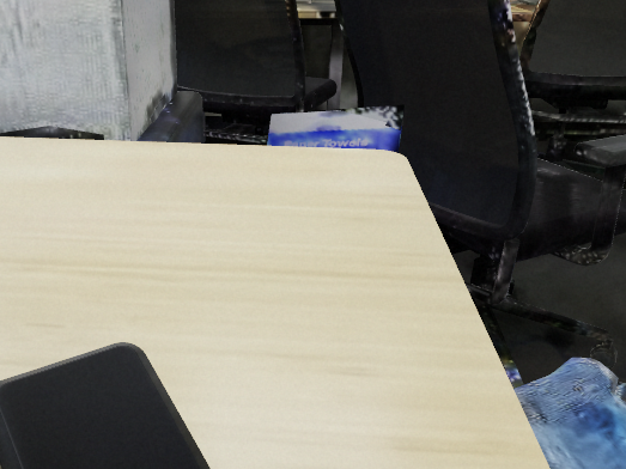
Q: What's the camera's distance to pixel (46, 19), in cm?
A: Around 63.4 centimetres.
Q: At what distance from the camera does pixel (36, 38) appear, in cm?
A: Around 64.2 centimetres.
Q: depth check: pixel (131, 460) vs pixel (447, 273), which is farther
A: Pixel (447, 273).
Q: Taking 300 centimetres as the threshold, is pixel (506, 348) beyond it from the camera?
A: Nope.
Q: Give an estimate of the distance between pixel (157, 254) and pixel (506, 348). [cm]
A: Around 137.2 centimetres.
